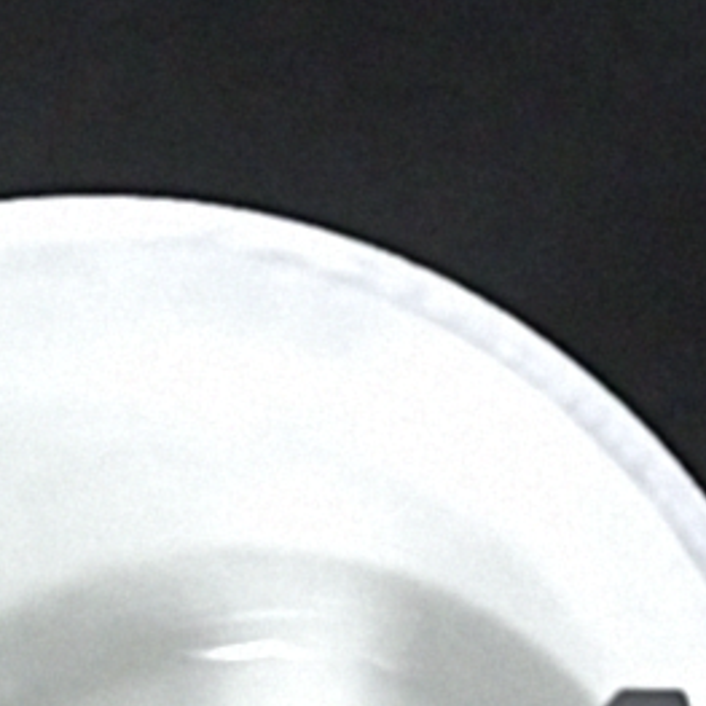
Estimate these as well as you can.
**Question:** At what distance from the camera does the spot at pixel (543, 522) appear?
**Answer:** Roughly 13.5 centimetres.

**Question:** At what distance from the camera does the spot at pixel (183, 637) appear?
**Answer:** Roughly 18.5 centimetres.

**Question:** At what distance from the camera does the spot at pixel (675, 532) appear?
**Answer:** Roughly 10.1 centimetres.

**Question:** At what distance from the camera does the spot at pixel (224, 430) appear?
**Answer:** Roughly 14.8 centimetres.

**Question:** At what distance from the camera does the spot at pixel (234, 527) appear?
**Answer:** Roughly 17.2 centimetres.

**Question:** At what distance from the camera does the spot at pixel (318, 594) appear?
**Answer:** Roughly 18.3 centimetres.

